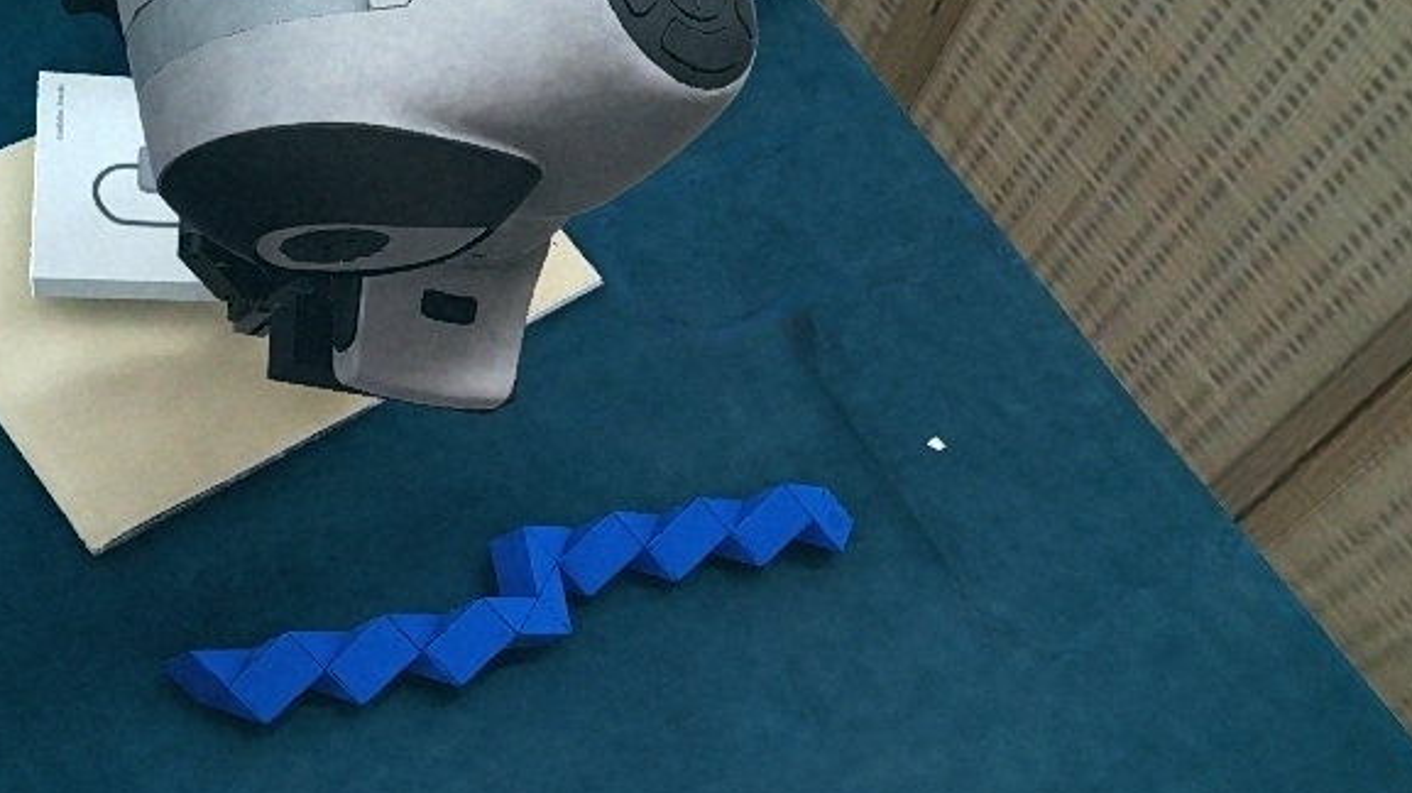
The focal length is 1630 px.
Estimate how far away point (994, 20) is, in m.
1.372
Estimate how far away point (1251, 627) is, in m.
0.821
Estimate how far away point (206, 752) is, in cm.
68.8
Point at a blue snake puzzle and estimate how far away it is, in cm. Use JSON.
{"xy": [258, 679], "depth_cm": 67.9}
